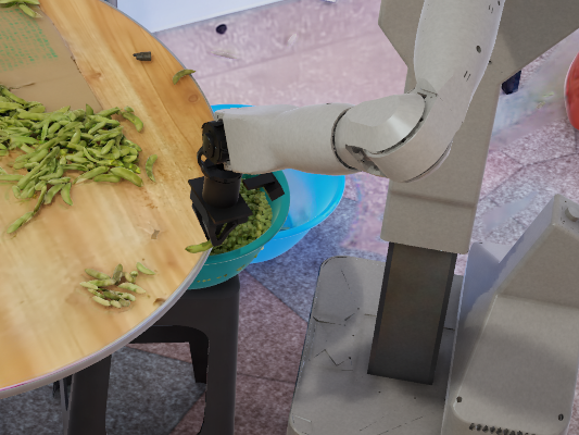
Could you figure out which of the spot at pixel (20,395) and the spot at pixel (242,37) is farther away? Return JSON. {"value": "spot at pixel (242,37)"}
Does the spot at pixel (88,282) fall at a range of less than 7 m from the camera? Return JSON. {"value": true}
distance camera the spot at pixel (447,52)
Give it in m. Return JSON. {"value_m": 3.56}
Is the spot at pixel (115,190) more than 8 m from where the picture was taken? Return JSON. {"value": false}
Tell me whether the spot at pixel (533,191) is closer to the camera than the spot at pixel (63,419). Return JSON. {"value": false}
Compute the norm of the vector from the spot at pixel (63,419) to the spot at pixel (20,395). Give it in m. Return JSON. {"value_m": 0.24}
